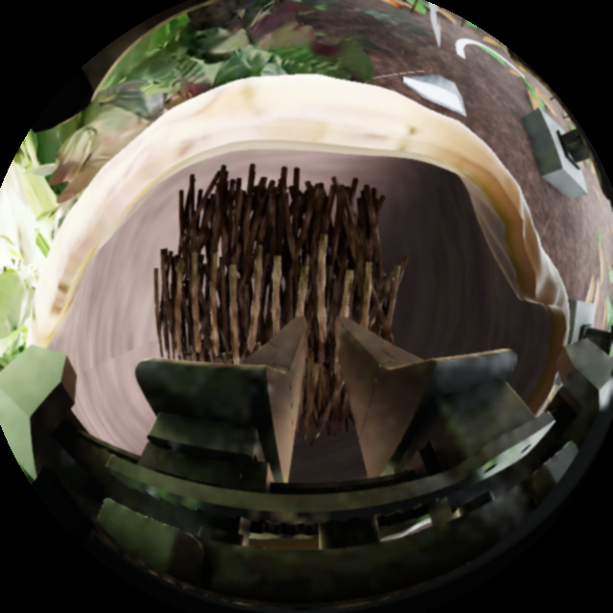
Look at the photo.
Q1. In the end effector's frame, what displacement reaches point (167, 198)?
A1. Left by 0.154 meters, up by 0.081 meters, forward by 0.129 meters.

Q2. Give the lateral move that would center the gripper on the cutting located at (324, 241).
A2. Right by 0.008 meters.

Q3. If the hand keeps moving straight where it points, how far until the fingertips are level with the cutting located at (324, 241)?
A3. 0.075 meters.

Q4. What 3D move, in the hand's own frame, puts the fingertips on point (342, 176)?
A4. Right by 0.032 meters, up by 0.091 meters, forward by 0.138 meters.

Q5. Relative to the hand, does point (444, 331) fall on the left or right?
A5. Right.

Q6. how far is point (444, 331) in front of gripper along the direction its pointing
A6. 0.073 meters.

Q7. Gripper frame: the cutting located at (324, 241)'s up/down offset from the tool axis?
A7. Up by 0.031 meters.

